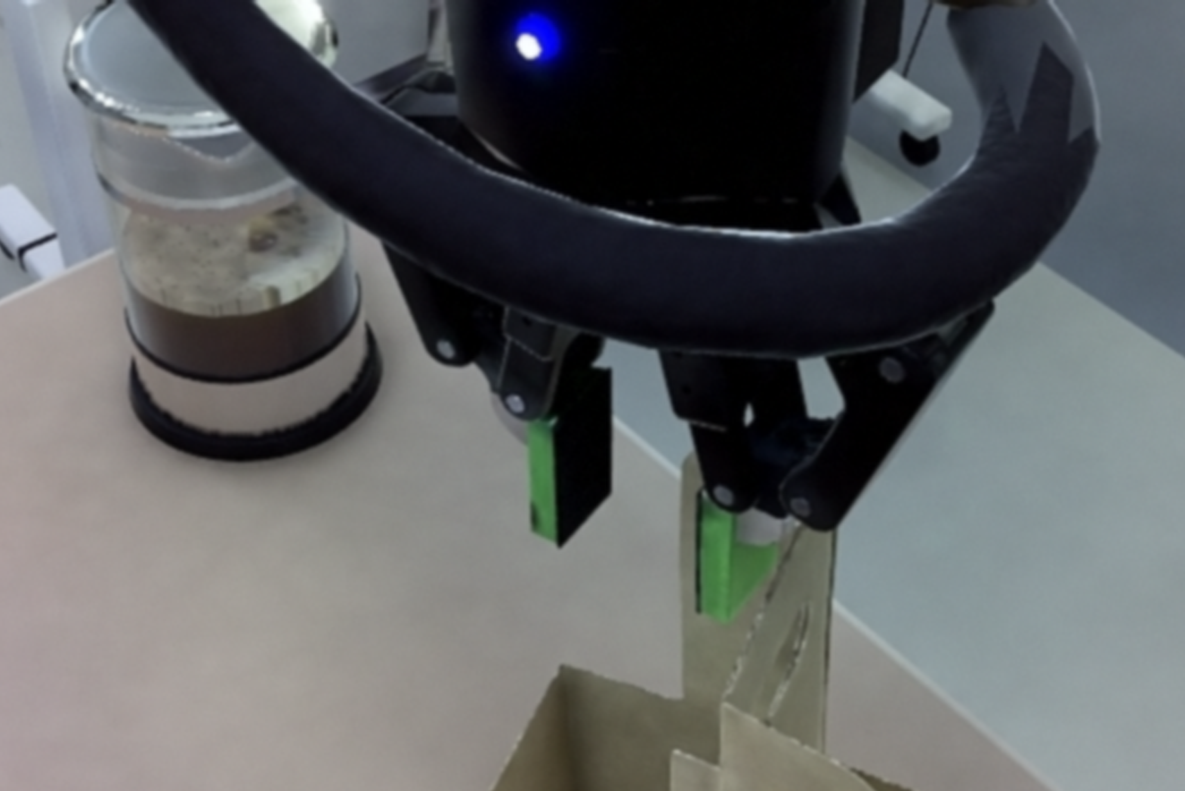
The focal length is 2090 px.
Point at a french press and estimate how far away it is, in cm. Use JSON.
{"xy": [275, 336], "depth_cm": 80.4}
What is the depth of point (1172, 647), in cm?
194.1
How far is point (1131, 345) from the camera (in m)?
2.236
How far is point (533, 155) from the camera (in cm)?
36.5
